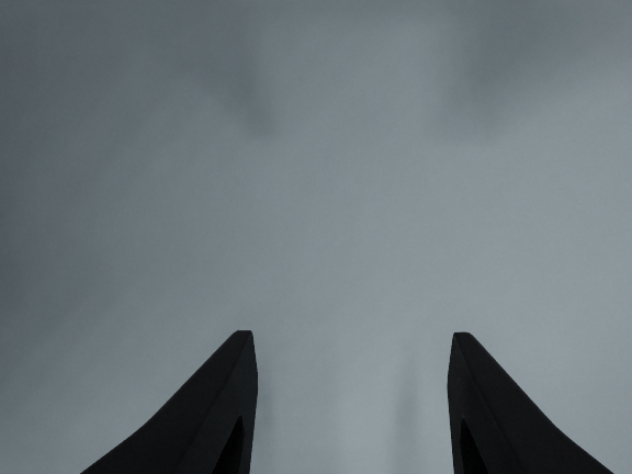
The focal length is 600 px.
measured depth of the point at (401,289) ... 15.1 cm
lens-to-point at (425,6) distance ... 12.0 cm
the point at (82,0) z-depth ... 12.5 cm
